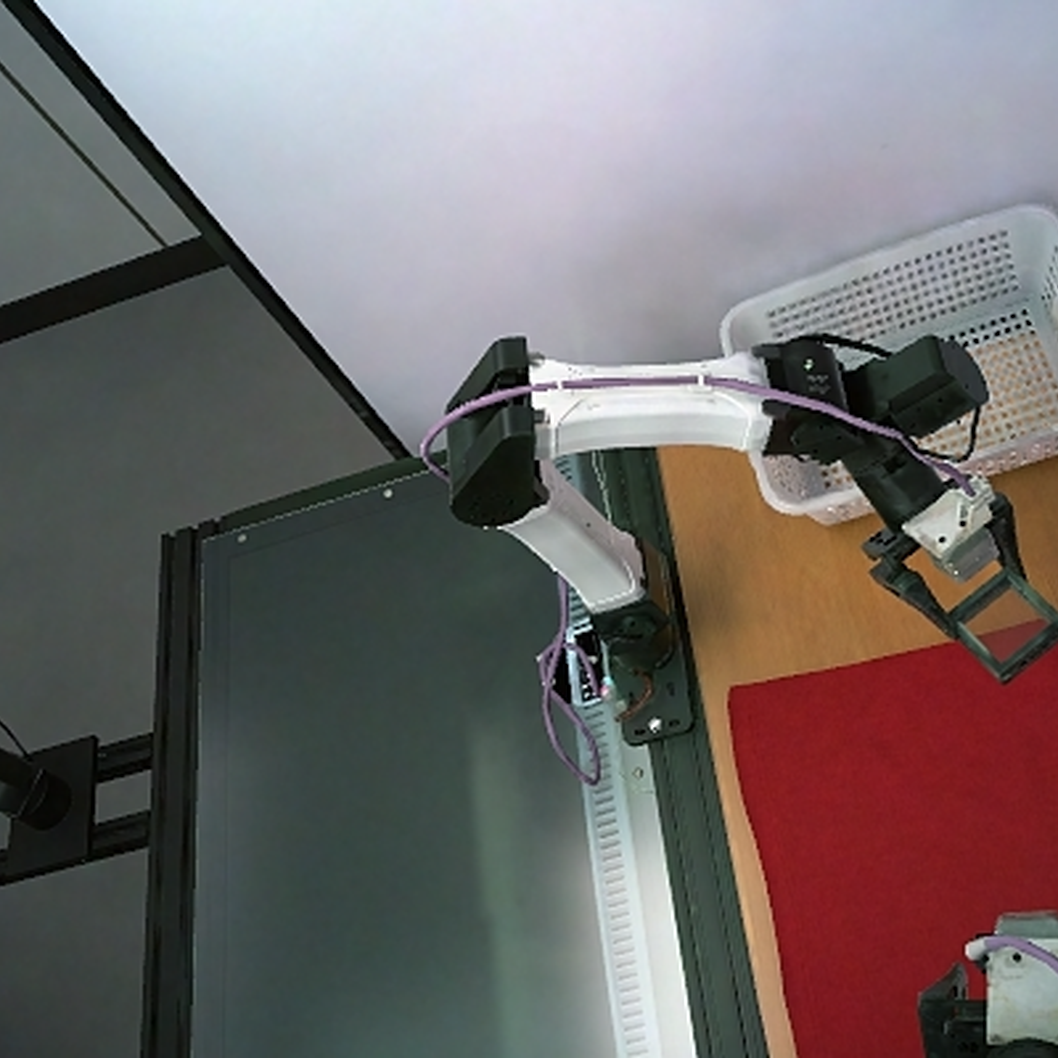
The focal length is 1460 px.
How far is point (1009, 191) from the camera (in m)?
1.427
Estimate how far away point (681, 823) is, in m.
1.357
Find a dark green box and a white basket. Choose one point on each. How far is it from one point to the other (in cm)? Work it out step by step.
Dark green box: pixel (1009, 641), depth ~ 117.0 cm
White basket: pixel (1032, 231), depth ~ 143.9 cm
Offset across the image ~ 39.4 cm
Depth offset = 143.9 - 117.0 = 26.9 cm
Straight-line distance = sqrt(offset across the image**2 + depth offset**2) = sqrt(39.4**2 + 26.9**2) = 47.7 cm
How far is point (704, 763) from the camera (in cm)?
137.8
